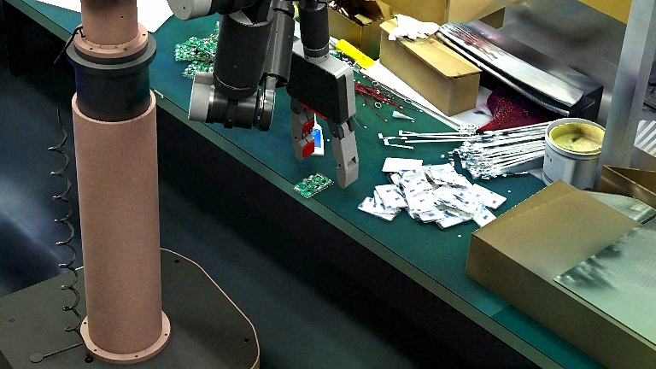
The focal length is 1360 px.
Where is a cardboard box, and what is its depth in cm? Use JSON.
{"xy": [426, 66], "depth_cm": 282.2}
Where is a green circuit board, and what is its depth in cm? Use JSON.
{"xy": [313, 186], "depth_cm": 259.7}
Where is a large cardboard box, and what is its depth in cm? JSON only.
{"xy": [541, 222], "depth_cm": 239.6}
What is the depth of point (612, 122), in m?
2.491
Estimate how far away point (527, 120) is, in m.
2.753
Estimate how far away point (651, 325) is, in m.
2.189
